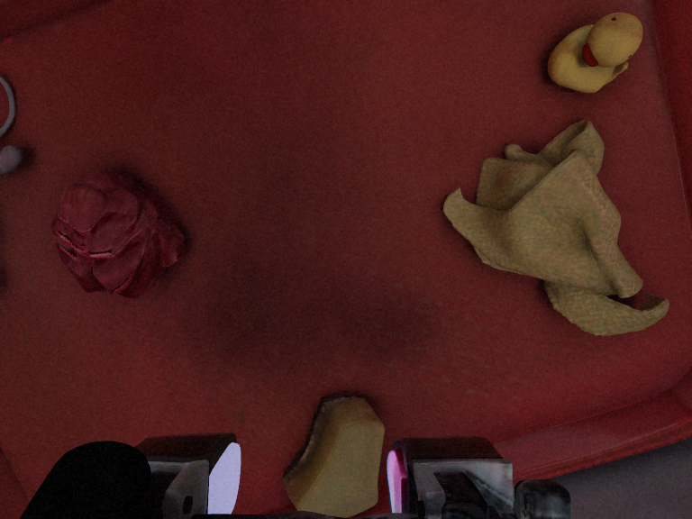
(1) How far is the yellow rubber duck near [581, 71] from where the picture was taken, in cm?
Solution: 17.8 centimeters
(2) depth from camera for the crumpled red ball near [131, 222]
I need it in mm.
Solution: 177 millimeters
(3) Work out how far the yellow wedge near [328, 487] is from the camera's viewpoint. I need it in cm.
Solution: 20.4 centimeters
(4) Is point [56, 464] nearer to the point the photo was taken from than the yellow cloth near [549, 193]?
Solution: Yep
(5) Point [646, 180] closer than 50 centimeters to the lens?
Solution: Yep
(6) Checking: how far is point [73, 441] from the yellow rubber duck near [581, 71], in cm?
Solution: 31.0 centimeters
